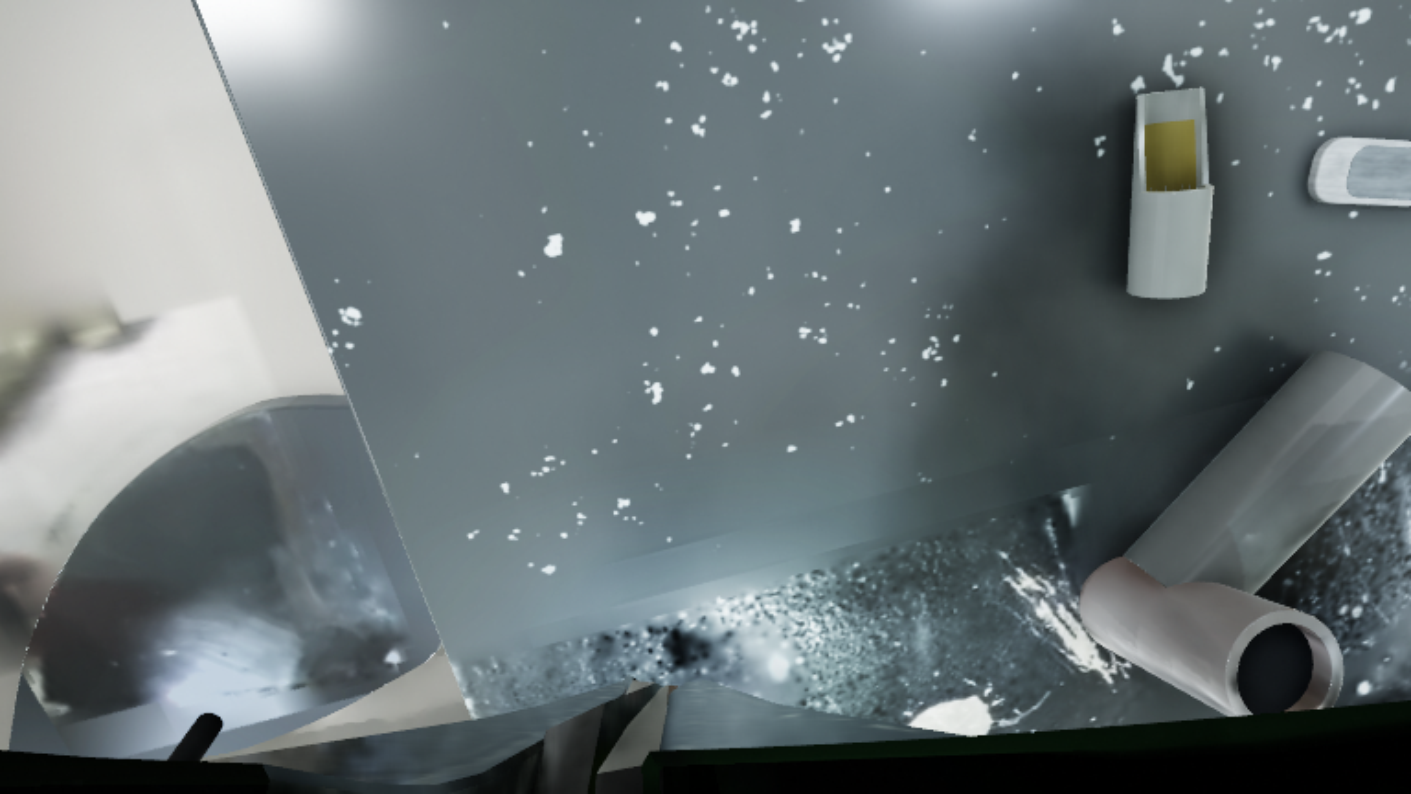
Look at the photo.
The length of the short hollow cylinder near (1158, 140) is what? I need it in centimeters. 6.1 centimeters
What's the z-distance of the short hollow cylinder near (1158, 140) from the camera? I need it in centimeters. 24.6 centimeters
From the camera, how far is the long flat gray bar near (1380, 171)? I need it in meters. 0.253 meters
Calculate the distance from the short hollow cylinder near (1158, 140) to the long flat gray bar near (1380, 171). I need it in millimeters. 74 millimeters
